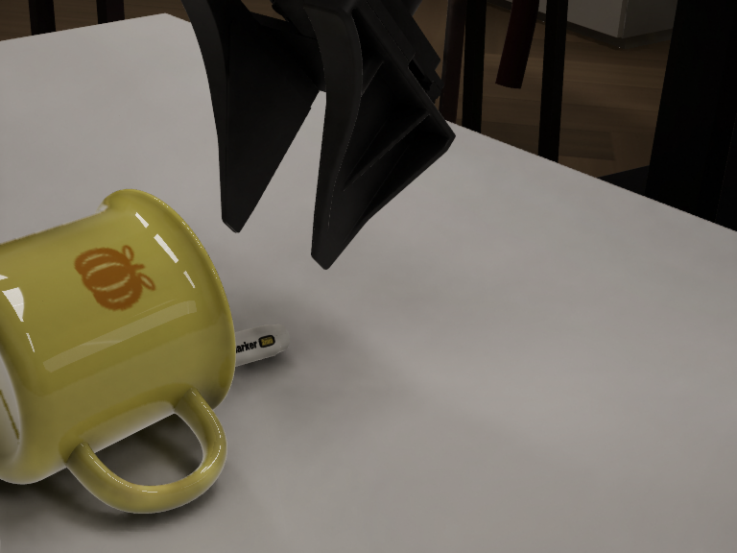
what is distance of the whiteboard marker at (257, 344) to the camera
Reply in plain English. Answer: Estimated at 588 mm.
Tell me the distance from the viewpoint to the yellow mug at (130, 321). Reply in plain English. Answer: The depth is 482 mm.
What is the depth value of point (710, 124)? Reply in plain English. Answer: It's 1091 mm away.
